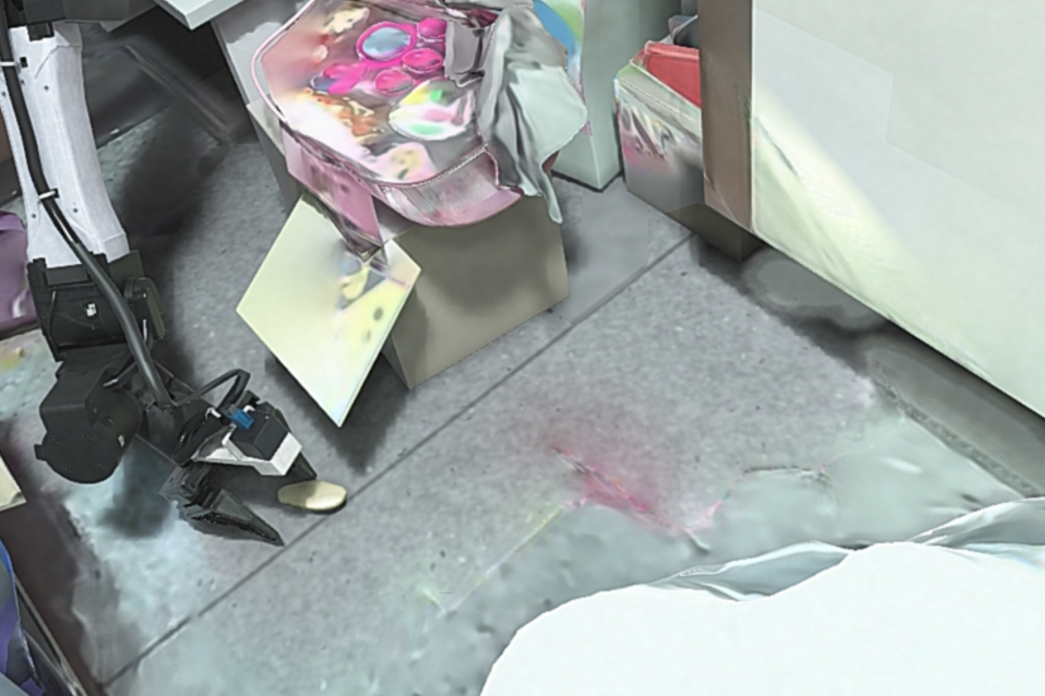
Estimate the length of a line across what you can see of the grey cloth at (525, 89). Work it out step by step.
Actual span ≈ 8.0 cm
Opposite edges: (476, 113), (566, 70)
Span in pixels = √((566 - 476)² + (113 - 70)²) = 100 px
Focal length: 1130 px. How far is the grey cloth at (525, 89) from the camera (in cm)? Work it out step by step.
Depth = focal length × actual span / span in pixels = 1130 × 8.0 / 100 = 90.4 cm
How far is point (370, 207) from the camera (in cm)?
89.2
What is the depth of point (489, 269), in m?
1.032
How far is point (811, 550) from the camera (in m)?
0.851
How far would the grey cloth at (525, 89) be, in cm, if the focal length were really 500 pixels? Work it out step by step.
Depth = focal length × actual span / span in pixels = 500 × 8.0 / 100 = 40.0 cm
